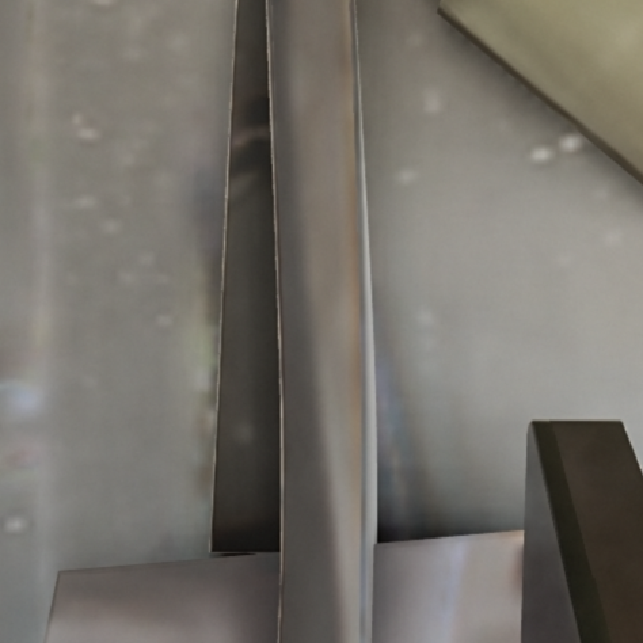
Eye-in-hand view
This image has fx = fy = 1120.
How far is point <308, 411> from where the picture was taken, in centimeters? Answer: Approximately 16.9 centimeters
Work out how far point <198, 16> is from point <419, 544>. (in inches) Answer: Approximately 4.3 inches
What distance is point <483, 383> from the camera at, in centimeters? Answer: Approximately 20.9 centimeters
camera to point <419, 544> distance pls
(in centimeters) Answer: Approximately 18.1 centimeters
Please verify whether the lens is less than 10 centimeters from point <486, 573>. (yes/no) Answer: No
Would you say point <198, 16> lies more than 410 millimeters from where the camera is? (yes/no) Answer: No
